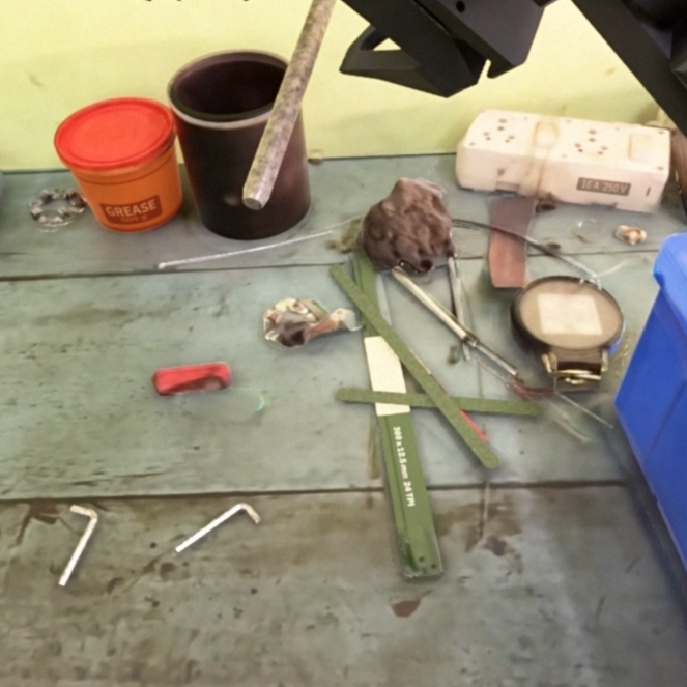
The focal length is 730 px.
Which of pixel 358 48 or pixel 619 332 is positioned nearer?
pixel 358 48

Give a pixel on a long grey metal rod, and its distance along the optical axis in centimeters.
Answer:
[286, 108], 29.4 centimeters

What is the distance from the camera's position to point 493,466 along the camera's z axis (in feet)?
1.783

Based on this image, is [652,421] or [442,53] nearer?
[442,53]

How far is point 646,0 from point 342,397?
1.578ft

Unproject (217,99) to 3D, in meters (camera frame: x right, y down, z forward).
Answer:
(-0.128, -0.246, 0.728)

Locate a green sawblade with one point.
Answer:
[366,394]

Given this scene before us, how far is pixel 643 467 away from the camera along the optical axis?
0.534 m

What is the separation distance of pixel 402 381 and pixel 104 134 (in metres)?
0.384

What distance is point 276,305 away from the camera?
67.0 cm

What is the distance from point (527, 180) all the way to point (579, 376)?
25.2 cm

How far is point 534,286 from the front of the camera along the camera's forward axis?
2.095ft

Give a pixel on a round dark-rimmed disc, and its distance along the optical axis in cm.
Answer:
(540,310), 62.2 cm

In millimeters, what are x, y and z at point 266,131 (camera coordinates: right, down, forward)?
(-31, -85, 290)

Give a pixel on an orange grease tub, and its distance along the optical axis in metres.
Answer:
(152, 204), 0.729 metres

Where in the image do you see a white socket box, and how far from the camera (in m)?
(588, 151), 0.713 m

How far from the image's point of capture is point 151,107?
73.7cm

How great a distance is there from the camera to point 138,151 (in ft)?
2.250

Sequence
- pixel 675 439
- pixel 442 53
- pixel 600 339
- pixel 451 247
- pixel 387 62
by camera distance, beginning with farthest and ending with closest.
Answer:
pixel 451 247 > pixel 600 339 > pixel 675 439 > pixel 387 62 > pixel 442 53

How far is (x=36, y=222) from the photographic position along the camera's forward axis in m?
0.766

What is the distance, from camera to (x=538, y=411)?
1.885 ft

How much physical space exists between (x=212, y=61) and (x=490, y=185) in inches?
12.04
